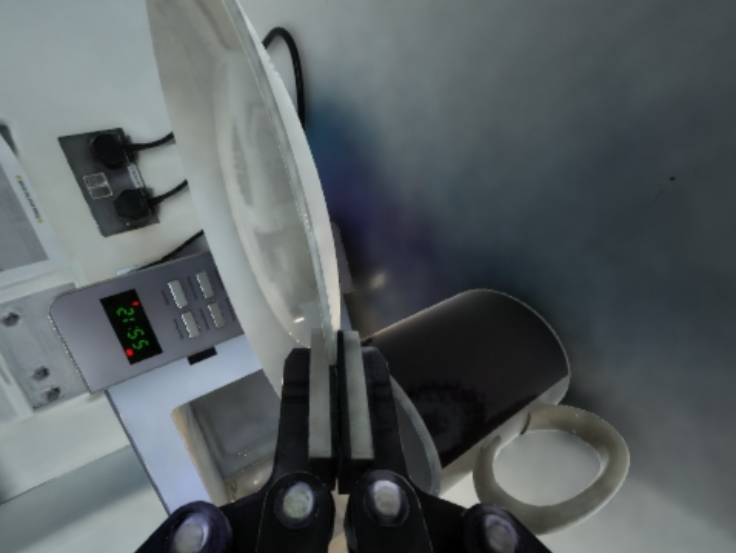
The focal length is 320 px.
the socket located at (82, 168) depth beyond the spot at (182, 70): 0.27 m
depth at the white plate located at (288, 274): 0.13 m
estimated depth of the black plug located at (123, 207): 0.43 m
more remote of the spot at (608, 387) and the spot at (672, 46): the spot at (608, 387)
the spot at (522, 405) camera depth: 0.16 m
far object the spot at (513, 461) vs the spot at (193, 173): the spot at (513, 461)
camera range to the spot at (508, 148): 0.18 m
